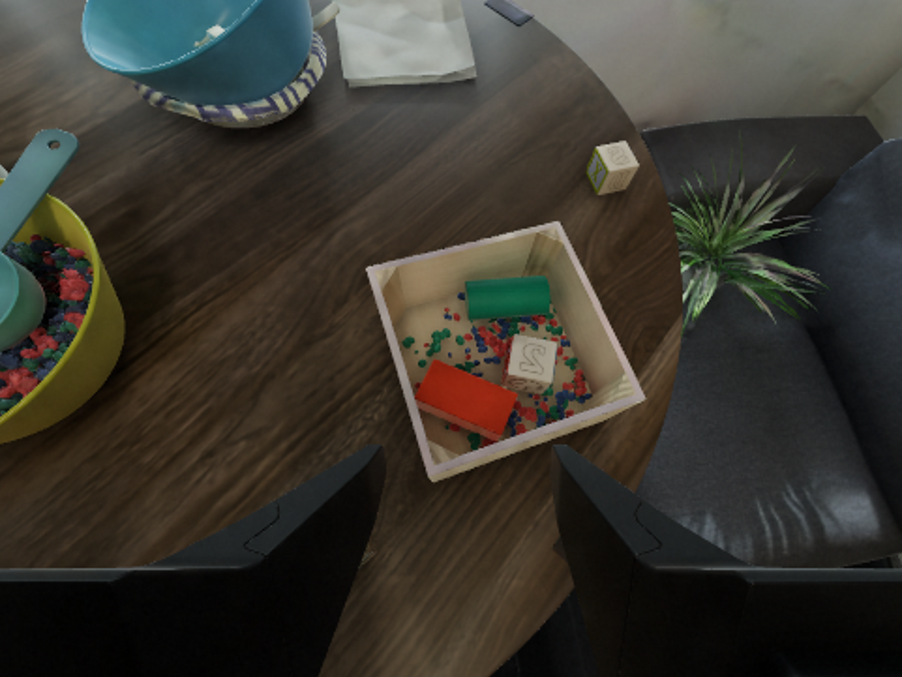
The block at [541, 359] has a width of 3.4 cm.
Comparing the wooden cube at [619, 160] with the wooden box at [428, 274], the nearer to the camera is the wooden box.
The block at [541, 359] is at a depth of 26.6 cm.
